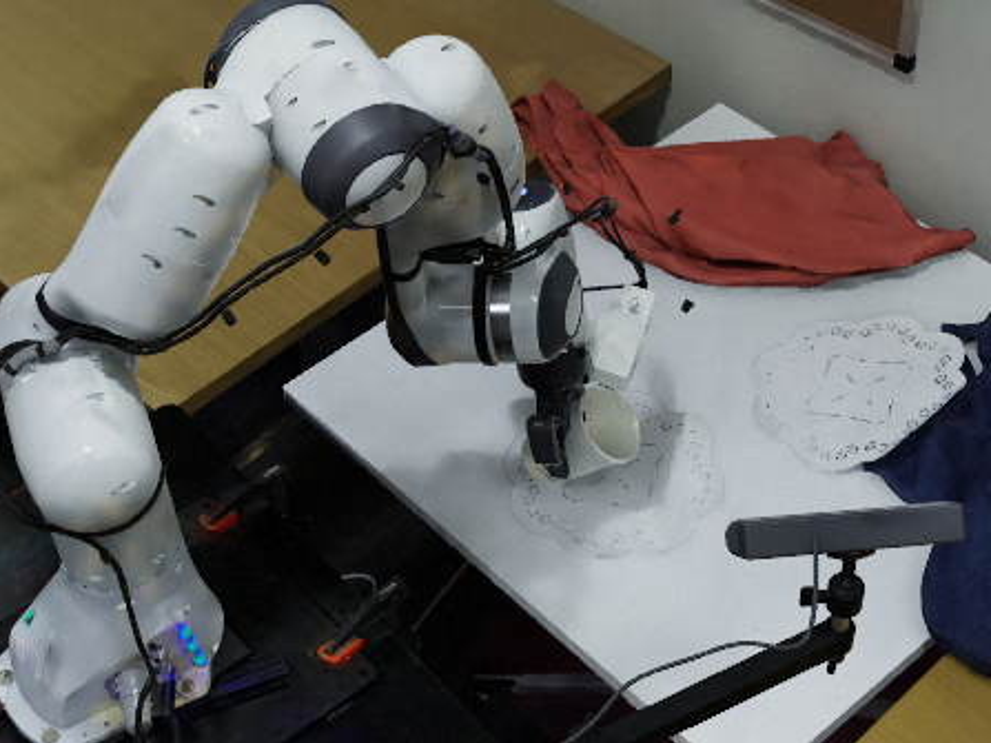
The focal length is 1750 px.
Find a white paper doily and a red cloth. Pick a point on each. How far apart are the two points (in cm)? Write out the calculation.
White paper doily: pixel (836, 435), depth ~ 198.6 cm
Red cloth: pixel (730, 187), depth ~ 218.3 cm
Difference across the image ~ 32.1 cm
Depth difference = 218.3 - 198.6 = 19.7 cm
Straight-line distance = sqrt(difference across the image**2 + depth difference**2) = sqrt(32.1**2 + 19.7**2) = 37.7 cm
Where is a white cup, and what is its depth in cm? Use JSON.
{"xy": [619, 438], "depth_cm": 190.8}
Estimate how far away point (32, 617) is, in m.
1.615
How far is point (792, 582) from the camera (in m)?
1.864
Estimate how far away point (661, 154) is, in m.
2.194
